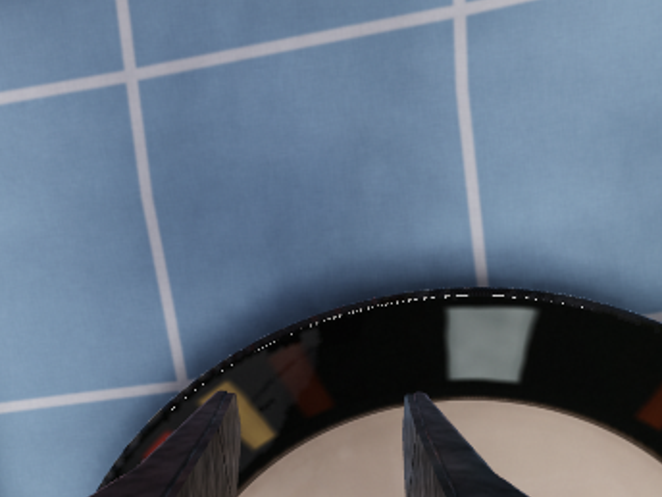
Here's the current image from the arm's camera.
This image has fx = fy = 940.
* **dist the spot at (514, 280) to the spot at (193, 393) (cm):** 8.7
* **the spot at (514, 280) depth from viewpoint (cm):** 24.2
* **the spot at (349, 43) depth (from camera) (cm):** 22.9
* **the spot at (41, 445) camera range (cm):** 25.6
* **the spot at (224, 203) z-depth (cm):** 23.9
